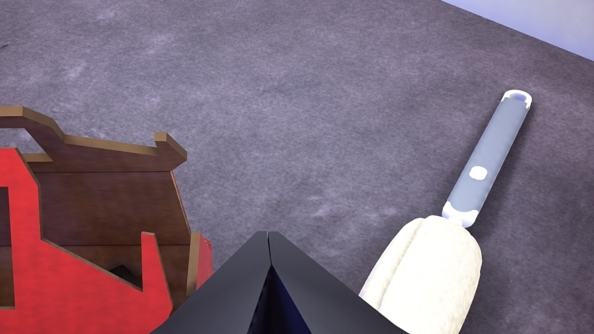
Aligning the TCP with the spot at x=13, y=268 requires a shift to the left.
Judging by the wrist camera, the tool tip reaches alignment with the brush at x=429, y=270 by moving down.
In the gripper's forward direction, the gap from the tips to the brush measures 0.23 meters.
